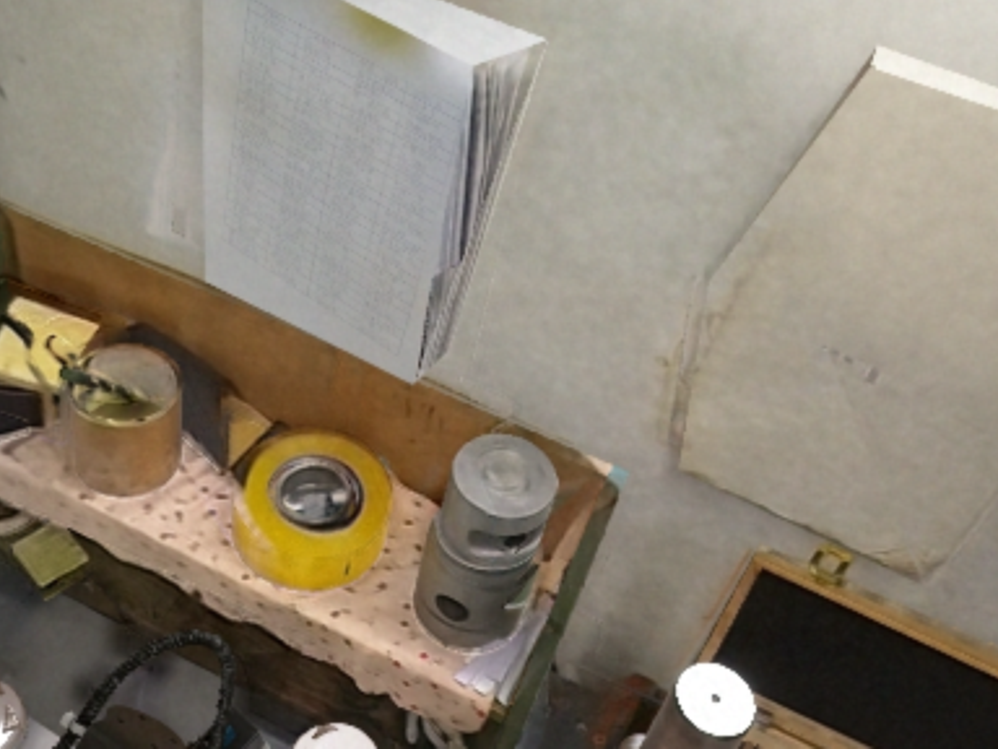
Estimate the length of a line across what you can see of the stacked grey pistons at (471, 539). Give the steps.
Real span ≈ 9.2 cm
Edge pixels: (429, 529), (542, 558)
Span in the image = √((542 − 429)² + (558 − 529)²) = 117 px
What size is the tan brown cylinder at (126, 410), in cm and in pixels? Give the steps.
Real span ≈ 13.1 cm
Edge pixels: (115, 343), (141, 496)
Span in the image = √((141 − 115)² + (496 − 343)²) = 155 px
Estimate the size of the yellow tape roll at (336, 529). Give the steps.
Real span ≈ 14.1 cm
Edge pixels: (311, 429), (311, 592)
Span in the image = 592 − 429 = 163 px
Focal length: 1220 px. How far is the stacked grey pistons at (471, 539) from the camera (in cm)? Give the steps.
Depth = focal length × real span ÷ span in the image = 1220 × 9.2 ÷ 117 = 95.9 cm
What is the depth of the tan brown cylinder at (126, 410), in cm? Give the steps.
Depth = focal length × real span ÷ span in the image = 1220 × 13.1 ÷ 155 = 103.1 cm
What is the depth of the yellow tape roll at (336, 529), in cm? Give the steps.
Depth = focal length × real span ÷ span in the image = 1220 × 14.1 ÷ 163 = 105.5 cm
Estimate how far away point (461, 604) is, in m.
0.939
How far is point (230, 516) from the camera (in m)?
1.038
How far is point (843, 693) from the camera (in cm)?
103.4
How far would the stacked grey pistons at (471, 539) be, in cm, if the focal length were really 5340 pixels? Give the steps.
Depth = focal length × real span ÷ span in the image = 5340 × 9.2 ÷ 117 = 419.9 cm
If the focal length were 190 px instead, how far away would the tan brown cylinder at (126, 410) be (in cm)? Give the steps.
Depth = focal length × real span ÷ span in the image = 190 × 13.1 ÷ 155 = 16.1 cm
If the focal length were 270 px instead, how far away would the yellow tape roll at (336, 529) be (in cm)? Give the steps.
Depth = focal length × real span ÷ span in the image = 270 × 14.1 ÷ 163 = 23.4 cm
